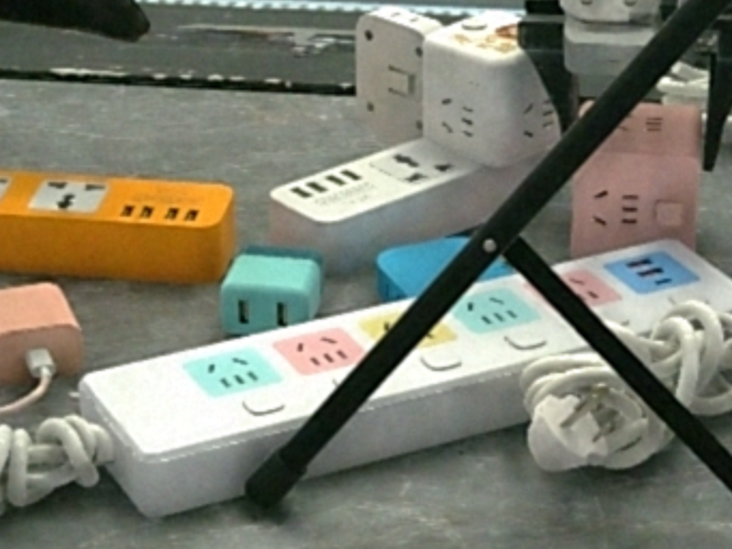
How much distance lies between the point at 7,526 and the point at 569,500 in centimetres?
23.0

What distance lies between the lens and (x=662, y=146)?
1.19m

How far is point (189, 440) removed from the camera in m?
1.02

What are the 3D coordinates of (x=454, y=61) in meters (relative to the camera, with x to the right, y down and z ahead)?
(0.043, -0.105, 1.241)

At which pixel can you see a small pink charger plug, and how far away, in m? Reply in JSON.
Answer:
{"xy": [37, 329], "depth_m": 1.111}

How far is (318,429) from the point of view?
3.278 feet

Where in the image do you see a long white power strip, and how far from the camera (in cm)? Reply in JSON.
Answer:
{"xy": [155, 423], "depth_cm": 102.8}

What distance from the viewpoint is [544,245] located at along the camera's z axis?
1.24 meters

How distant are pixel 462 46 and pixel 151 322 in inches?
8.31

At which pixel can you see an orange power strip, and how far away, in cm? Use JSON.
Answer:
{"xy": [1, 228], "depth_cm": 121.0}

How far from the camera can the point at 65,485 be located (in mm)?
1043

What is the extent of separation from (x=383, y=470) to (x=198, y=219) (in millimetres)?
202

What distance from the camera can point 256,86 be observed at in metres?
1.43

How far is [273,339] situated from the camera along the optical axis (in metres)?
1.09

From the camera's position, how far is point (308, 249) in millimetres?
1180

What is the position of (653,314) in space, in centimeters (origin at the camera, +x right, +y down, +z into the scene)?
(12.8, 1.8, 111.3)
